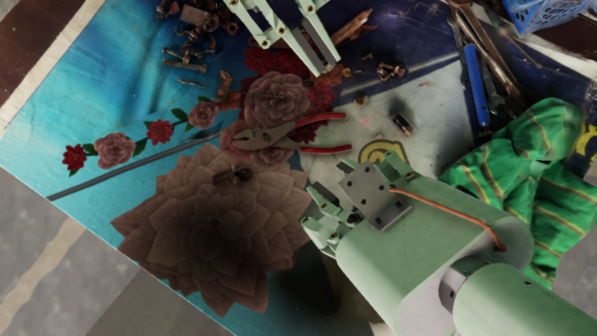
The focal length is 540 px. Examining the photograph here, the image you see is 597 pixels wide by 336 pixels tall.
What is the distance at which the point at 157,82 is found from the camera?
0.804 metres

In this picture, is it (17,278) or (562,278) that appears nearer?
(562,278)

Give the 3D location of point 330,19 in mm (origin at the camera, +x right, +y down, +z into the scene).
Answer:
(48, -222, 804)

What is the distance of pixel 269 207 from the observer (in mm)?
742

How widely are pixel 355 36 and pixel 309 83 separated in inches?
3.78

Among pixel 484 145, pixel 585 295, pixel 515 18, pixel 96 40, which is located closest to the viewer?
pixel 484 145

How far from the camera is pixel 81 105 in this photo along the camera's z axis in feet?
2.646

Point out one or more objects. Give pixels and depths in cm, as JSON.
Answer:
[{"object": "large rusty spanner", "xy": [523, 91], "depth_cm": 73.5}, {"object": "small hex coupling", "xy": [402, 123], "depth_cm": 73.9}, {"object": "red handled pliers", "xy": [264, 135], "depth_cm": 75.7}, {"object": "rusty metal scrap", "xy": [341, 34], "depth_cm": 78.3}, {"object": "metal spanners", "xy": [507, 101], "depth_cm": 73.6}]

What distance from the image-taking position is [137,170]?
0.772 metres

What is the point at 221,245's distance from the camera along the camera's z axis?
73.5 cm

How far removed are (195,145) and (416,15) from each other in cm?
37.5

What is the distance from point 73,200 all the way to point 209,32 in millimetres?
317

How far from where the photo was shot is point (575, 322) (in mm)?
233

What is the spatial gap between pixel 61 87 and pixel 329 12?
0.422m

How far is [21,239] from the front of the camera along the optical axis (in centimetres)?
159.5

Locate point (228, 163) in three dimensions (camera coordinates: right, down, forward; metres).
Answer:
(-0.100, -0.006, 0.763)

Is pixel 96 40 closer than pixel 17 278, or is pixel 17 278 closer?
pixel 96 40

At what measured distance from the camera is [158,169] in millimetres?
770
